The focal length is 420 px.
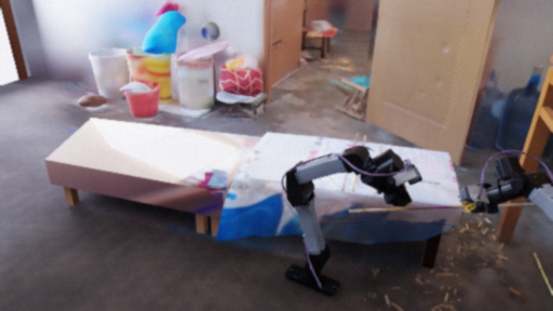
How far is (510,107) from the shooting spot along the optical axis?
8.436ft

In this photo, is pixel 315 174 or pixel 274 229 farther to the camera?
pixel 274 229

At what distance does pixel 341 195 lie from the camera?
157.8 cm

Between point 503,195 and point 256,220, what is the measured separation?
0.86 meters

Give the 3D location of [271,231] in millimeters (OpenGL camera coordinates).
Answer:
(-19, -295, -1644)

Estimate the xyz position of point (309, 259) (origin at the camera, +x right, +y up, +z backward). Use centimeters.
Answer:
(11.5, -36.3, -147.9)

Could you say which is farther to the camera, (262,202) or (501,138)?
(501,138)

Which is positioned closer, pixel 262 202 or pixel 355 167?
pixel 355 167

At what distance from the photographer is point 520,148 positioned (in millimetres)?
2600

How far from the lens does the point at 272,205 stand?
5.311ft

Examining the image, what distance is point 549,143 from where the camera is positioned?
76.90 inches

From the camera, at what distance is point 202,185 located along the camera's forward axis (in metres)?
1.69

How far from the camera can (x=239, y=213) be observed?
1.62 metres

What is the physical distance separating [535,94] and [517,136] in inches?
10.48

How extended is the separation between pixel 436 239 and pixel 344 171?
0.57 meters

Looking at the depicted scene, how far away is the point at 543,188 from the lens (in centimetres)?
119.8

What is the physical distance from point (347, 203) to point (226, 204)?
455mm
